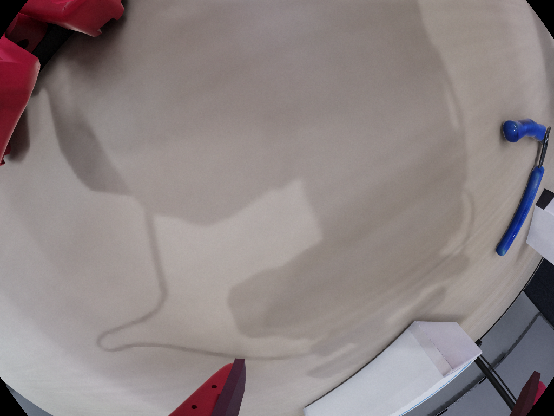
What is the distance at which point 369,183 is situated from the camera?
0.07m

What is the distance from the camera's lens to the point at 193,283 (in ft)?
0.22

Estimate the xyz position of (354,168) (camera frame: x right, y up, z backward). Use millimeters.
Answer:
(23, 12, -62)

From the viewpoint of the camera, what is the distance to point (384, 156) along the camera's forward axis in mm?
63

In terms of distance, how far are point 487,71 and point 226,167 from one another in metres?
0.12

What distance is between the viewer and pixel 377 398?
99mm

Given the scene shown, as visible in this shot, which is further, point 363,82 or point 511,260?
point 511,260

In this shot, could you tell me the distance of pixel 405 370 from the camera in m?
0.10

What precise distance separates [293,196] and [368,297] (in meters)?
0.06

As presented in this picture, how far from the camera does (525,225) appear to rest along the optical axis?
0.403 ft

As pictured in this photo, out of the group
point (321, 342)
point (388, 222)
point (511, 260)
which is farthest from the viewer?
point (511, 260)

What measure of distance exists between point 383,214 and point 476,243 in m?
0.09

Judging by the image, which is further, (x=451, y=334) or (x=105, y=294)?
(x=451, y=334)

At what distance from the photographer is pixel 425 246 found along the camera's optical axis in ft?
0.28

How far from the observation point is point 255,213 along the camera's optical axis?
62 millimetres

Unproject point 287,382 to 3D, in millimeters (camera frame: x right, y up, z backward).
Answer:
(6, -111, -112)
